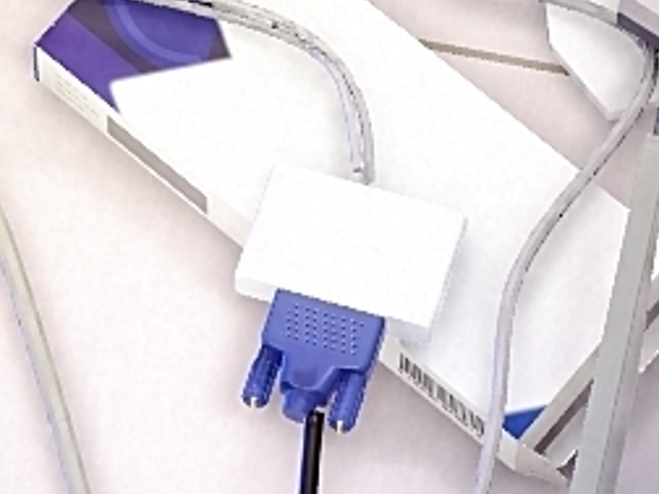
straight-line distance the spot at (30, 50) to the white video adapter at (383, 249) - 0.4ft
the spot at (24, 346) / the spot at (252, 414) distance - 0.2ft
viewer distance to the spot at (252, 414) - 5.5ft
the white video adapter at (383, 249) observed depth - 5.5ft
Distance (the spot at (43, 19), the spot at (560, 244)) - 0.6ft
